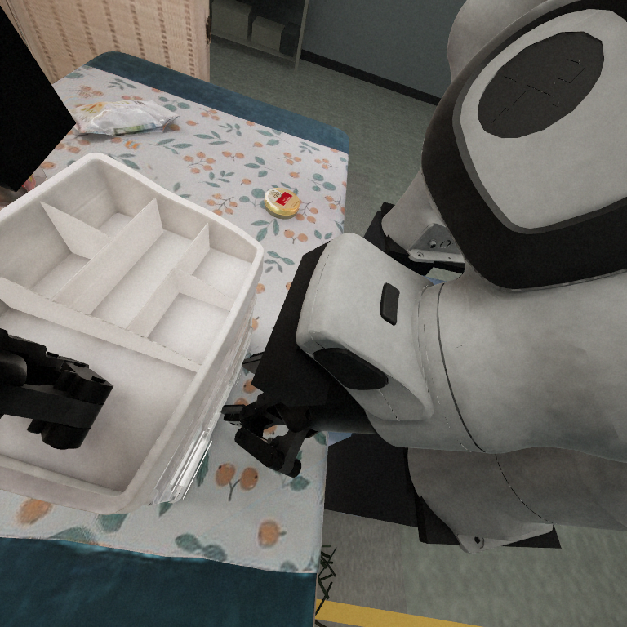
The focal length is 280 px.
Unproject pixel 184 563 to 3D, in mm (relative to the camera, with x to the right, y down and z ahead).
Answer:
(-136, 263, 296)

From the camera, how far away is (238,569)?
30.5 cm

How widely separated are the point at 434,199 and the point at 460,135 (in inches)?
1.06

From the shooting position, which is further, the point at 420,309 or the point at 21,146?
the point at 420,309

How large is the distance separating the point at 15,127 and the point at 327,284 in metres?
0.096

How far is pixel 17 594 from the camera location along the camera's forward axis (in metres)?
0.259

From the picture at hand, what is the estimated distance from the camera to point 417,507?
1.235 feet

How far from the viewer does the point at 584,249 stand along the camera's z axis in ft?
0.283

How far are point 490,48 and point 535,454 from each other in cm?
29.1

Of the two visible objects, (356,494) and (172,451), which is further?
(356,494)

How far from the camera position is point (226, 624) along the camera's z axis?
281 millimetres

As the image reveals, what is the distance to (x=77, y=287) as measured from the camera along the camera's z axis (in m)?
0.193

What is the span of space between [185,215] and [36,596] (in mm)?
376

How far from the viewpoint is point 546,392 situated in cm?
9.9

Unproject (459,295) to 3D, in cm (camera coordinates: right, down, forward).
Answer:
(6.5, -0.8, 12.6)

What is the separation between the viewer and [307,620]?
29.7 centimetres

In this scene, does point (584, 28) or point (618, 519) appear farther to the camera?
point (618, 519)
